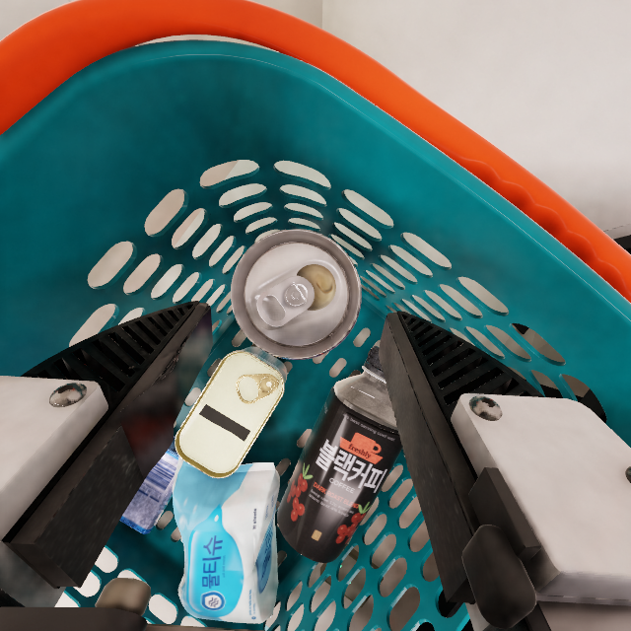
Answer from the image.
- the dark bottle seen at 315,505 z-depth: 8.1 inches
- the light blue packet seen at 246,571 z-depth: 8.4 inches
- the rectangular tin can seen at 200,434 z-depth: 8.7 inches
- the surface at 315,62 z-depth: 3.4 inches
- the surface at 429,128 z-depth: 3.6 inches
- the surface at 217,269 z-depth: 7.1 inches
